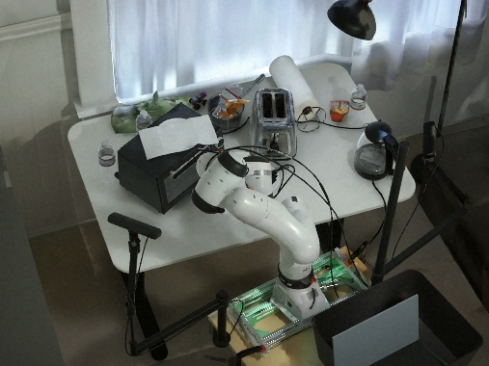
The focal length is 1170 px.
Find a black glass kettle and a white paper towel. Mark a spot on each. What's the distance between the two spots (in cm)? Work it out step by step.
Black glass kettle: at (372, 163), depth ≈ 439.6 cm
White paper towel: at (181, 134), depth ≈ 436.5 cm
Gap in the image plane ≈ 72.6 cm
Depth gap = 439.6 - 436.5 = 3.1 cm
Straight-line distance = √(gap in the image plane² + depth gap²) = √(72.6² + 3.1²) = 72.7 cm
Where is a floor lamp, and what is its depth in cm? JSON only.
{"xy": [348, 10], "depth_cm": 422.0}
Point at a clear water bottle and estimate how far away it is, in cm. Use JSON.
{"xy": [356, 106], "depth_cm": 459.6}
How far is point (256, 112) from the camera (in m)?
4.500
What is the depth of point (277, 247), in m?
5.227
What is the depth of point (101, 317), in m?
4.986
